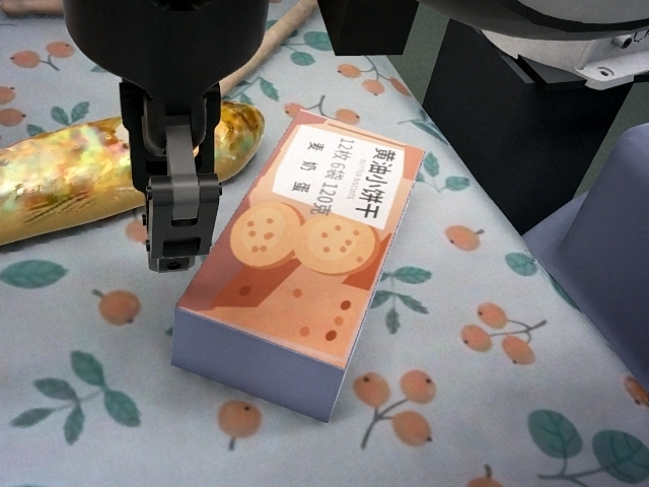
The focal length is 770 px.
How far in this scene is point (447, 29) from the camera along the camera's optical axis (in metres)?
0.819

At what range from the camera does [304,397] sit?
0.405 metres

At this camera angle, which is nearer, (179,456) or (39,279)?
(179,456)

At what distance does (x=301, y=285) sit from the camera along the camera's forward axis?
0.416m

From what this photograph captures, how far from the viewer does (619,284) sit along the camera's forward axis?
713 millimetres

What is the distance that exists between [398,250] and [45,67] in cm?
31.0

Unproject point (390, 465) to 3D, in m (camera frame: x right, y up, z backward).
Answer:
(0.035, -0.116, -0.404)

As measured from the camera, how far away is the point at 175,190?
0.913 ft

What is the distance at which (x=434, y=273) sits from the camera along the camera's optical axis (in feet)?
1.681

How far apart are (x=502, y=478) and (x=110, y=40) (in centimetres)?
29.5

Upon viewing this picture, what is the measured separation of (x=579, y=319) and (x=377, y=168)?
16.5 cm

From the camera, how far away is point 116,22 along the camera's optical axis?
254 mm

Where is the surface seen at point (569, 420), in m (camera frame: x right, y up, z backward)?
(0.141, -0.102, -0.445)

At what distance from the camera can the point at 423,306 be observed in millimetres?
489

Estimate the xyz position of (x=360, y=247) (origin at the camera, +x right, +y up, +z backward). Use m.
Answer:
(0.021, -0.002, -0.445)

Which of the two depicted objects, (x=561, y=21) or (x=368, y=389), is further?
(x=368, y=389)

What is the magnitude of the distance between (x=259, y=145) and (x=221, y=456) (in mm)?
244

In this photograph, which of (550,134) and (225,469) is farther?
(550,134)

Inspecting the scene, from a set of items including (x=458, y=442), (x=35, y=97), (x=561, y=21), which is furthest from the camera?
(x=35, y=97)

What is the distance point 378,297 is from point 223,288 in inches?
4.76

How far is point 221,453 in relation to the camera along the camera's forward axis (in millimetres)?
391

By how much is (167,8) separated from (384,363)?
26.4 cm

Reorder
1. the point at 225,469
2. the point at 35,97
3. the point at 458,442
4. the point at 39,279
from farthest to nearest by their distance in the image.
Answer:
the point at 35,97
the point at 39,279
the point at 458,442
the point at 225,469
